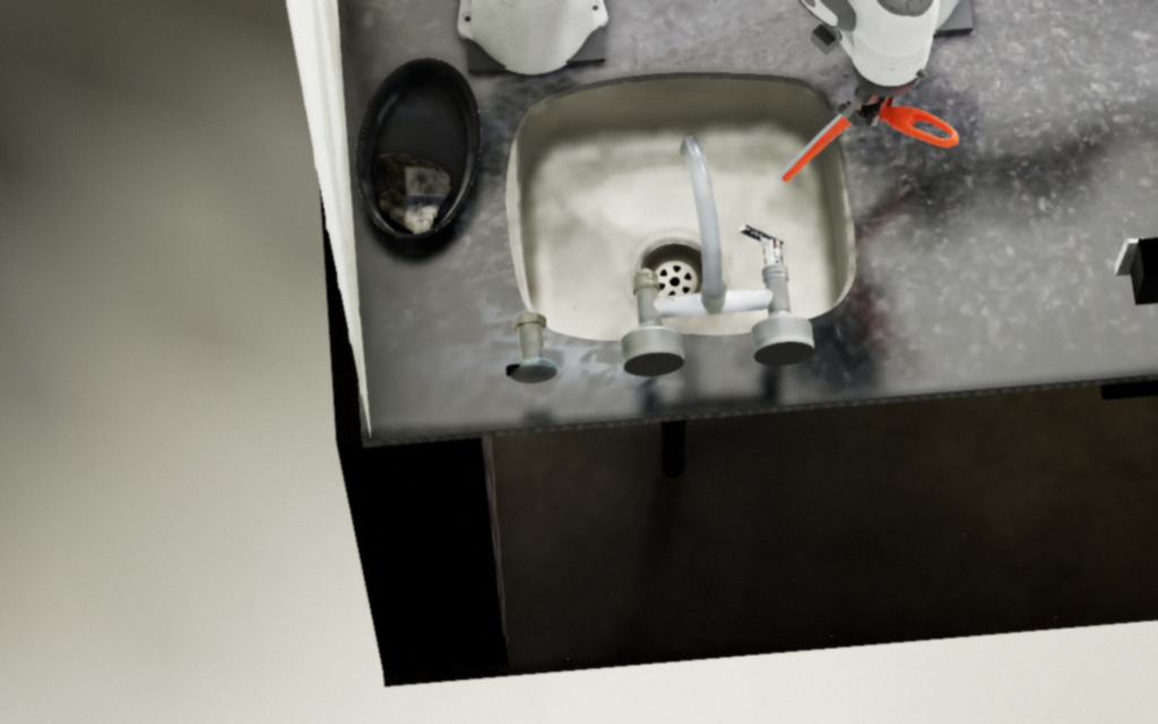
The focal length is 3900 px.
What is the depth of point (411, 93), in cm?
484.0
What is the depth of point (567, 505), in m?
5.58
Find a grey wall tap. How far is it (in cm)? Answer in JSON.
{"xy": [771, 334], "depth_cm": 450.1}
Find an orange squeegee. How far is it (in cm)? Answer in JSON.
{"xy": [898, 115], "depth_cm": 449.4}
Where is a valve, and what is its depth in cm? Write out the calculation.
Location: (537, 371)
Edges: (518, 315), (535, 383)
Size in the image = √((535 − 518)² + (383 − 315)²) = 70 px
Actual size ≈ 8.1 cm
Depth = focal length × actual size ÷ size in the image = 3900 × 8.1 ÷ 70 = 451.3 cm
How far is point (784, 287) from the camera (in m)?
4.55
